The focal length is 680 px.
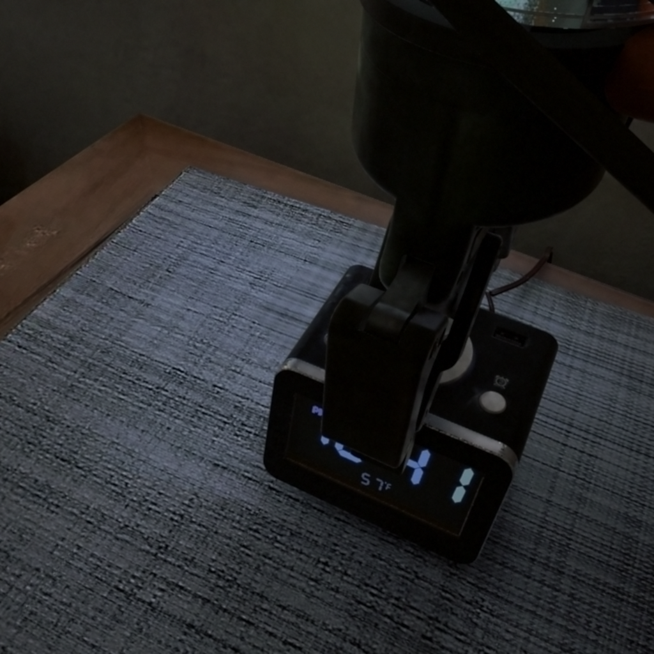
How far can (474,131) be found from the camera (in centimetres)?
15.9

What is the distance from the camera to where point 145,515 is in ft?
1.004

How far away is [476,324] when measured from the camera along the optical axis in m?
0.286

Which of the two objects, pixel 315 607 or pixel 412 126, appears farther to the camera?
pixel 315 607

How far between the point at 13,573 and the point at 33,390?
3.83 inches

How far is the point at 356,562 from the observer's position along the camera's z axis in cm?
29.6

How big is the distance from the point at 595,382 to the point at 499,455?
0.150 meters

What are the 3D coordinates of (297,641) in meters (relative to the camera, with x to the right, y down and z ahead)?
(-0.012, 0.126, 0.273)

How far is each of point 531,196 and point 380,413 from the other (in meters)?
0.070

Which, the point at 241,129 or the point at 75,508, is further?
the point at 241,129

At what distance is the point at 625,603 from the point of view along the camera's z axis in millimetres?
289

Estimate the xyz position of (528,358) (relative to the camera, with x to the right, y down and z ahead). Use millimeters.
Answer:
(81, 13, 275)

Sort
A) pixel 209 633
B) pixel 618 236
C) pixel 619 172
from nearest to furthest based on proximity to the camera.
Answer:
1. pixel 619 172
2. pixel 209 633
3. pixel 618 236

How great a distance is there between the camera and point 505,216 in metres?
0.174

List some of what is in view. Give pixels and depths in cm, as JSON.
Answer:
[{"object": "power cord", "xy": [547, 253], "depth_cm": 43.3}]

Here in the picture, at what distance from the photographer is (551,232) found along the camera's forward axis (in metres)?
0.514

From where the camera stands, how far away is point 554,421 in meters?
0.350

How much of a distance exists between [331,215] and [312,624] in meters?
0.260
